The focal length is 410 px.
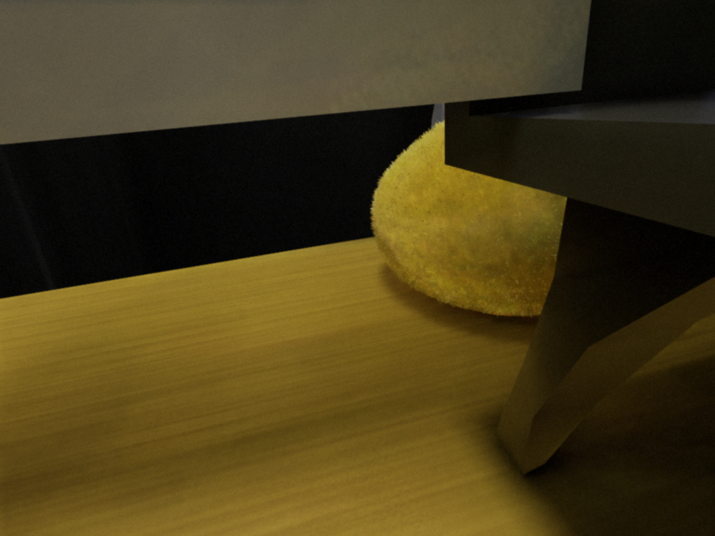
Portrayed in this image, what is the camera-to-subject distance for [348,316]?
0.894ft

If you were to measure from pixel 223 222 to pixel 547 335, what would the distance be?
64.2 centimetres

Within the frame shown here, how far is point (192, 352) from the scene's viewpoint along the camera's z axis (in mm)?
248

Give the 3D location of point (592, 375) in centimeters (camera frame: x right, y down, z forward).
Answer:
(6.4, 2.9, 11.3)

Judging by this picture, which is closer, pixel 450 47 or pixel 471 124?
pixel 450 47

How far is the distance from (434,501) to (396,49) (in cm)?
14.1

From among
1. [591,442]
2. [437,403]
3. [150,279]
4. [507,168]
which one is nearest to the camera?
[507,168]

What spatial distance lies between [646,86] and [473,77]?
0.075 m

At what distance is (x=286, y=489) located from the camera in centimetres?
15.5

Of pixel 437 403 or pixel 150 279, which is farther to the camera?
pixel 150 279

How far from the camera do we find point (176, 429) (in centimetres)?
18.9

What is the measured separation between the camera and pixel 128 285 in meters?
0.358

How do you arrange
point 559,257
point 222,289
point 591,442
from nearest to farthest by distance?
point 559,257 → point 591,442 → point 222,289

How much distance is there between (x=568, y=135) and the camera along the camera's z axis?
8.1cm

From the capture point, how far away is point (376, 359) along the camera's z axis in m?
0.225

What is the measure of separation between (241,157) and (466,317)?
1.750ft

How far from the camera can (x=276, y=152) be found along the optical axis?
67.8cm

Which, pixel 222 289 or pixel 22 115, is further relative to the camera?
pixel 222 289

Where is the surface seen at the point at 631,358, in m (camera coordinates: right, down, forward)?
(0.073, 0.024, 0.111)

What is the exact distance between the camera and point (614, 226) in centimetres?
9.8

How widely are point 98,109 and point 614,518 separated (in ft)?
0.588

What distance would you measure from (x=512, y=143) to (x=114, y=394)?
224mm

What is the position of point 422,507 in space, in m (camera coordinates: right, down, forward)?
(0.022, 0.083, 0.143)
